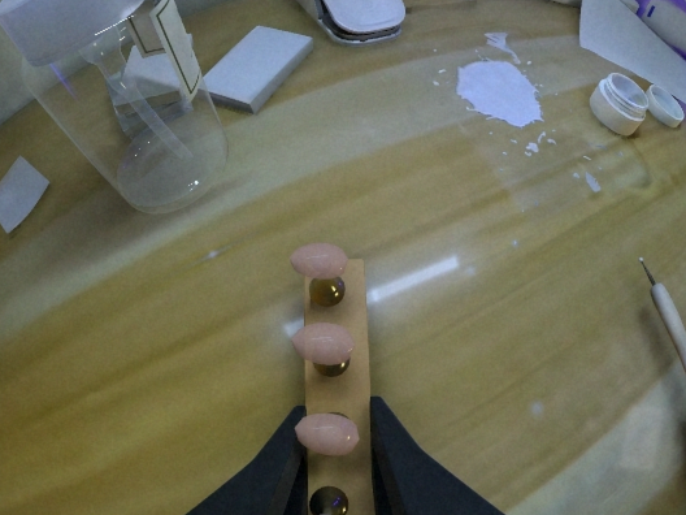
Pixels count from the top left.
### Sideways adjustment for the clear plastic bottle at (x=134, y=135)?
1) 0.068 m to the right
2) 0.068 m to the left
2)

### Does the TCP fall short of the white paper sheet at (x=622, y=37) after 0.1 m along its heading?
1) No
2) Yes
2)

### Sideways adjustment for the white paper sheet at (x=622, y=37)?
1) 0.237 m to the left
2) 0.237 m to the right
2)

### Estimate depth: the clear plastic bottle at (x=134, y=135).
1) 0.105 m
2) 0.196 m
1)

